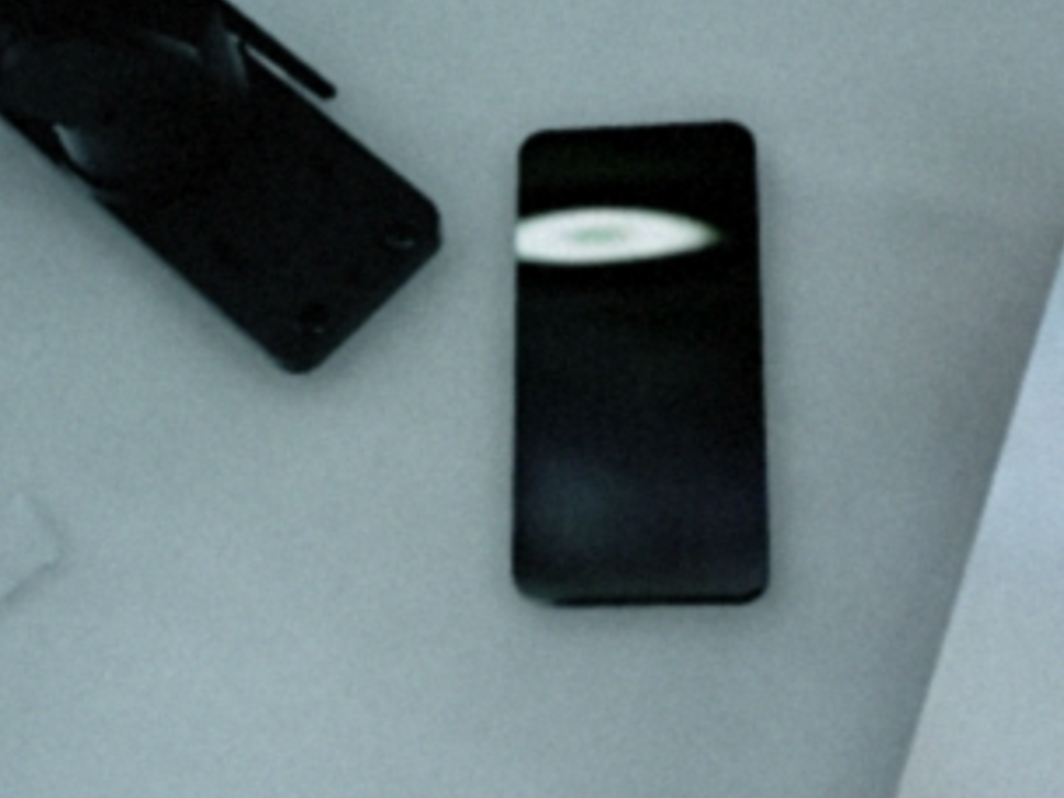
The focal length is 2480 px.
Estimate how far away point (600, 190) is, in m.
0.766
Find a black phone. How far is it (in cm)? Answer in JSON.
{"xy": [631, 355], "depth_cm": 74.0}
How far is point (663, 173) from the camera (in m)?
0.765
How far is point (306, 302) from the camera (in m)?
0.756
